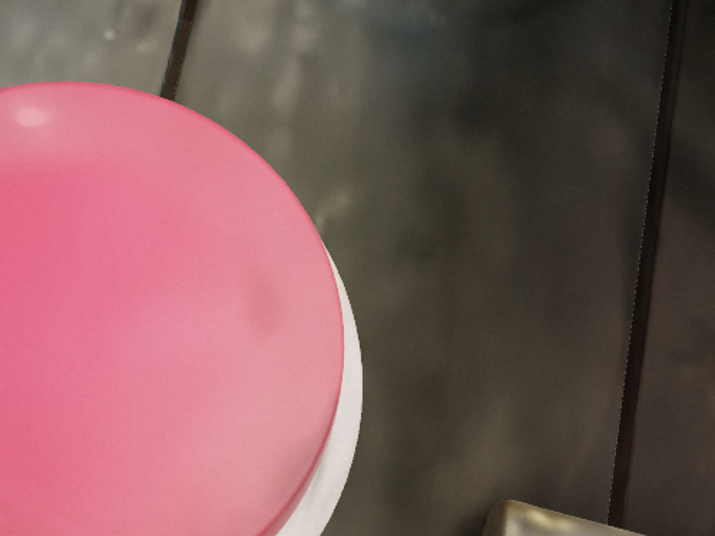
(1) Distance of pixel (244, 370) from the lens?
(A) 13.8 centimetres
(B) 53.1 centimetres
(C) 27.1 centimetres
(D) 7.0 centimetres
Solution: C
(2) Please report how much more distance separates the camera from pixel (172, 78) than from pixel (664, 434).
(A) 57.1 centimetres
(B) 26.6 centimetres
Solution: B
(3) does the camera sit more than 18 centimetres from pixel (307, 351)
(A) No
(B) Yes
Solution: B
(4) Given 20 centimetres, is pixel (33, 184) nearer the camera than that?
(A) Yes
(B) No
Solution: B
